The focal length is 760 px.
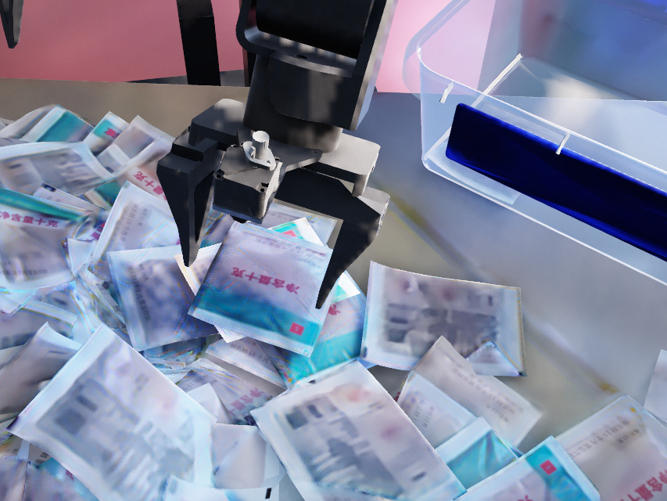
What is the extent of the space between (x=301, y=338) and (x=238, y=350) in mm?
47

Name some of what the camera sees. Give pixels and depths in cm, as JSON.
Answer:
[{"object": "packet", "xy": [367, 437], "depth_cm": 44.8}]

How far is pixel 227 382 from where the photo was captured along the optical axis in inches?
19.05

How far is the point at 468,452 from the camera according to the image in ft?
1.515

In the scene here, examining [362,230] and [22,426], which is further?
[362,230]

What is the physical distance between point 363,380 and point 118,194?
0.225 metres

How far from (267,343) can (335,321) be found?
0.051m

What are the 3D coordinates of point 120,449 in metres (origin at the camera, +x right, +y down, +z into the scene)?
(-0.111, 0.104, 0.394)

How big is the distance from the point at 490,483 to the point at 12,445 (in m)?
0.264

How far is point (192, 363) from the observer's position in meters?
0.493

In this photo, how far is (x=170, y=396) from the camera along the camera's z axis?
0.430 meters

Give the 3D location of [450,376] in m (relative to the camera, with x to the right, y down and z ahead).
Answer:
(0.076, 0.083, 0.499)

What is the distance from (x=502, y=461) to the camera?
461 millimetres

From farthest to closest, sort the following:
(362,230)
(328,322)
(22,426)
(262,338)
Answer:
(328,322), (262,338), (362,230), (22,426)

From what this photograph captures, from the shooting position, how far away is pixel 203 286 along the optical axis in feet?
1.645

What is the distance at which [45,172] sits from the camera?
0.562m

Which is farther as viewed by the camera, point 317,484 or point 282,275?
point 282,275

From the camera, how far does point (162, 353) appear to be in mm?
495
